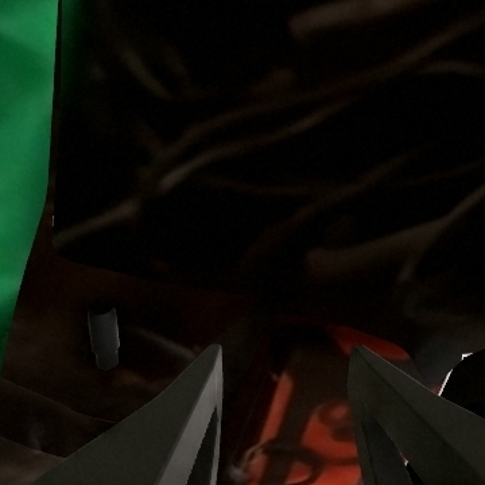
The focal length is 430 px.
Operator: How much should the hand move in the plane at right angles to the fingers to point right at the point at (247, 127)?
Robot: Correction is 10 mm to the left and 55 mm up.
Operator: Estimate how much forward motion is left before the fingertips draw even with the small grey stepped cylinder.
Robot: It's 74 mm.
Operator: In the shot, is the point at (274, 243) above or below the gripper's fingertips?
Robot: The point at (274, 243) appears above the gripper's fingertips in the shot.
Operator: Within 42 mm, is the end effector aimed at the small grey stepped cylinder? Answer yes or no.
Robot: No.
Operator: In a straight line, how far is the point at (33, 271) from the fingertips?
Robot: It's 131 mm.
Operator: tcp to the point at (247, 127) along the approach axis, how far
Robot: 32 mm in the pointing direction.
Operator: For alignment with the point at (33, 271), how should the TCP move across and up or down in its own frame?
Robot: The sideways and vertical offset from the gripper's axis to the point at (33, 271) is 105 mm to the left and 13 mm down.
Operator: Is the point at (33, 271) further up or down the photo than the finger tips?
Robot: In the photo, the point at (33, 271) appears further up.
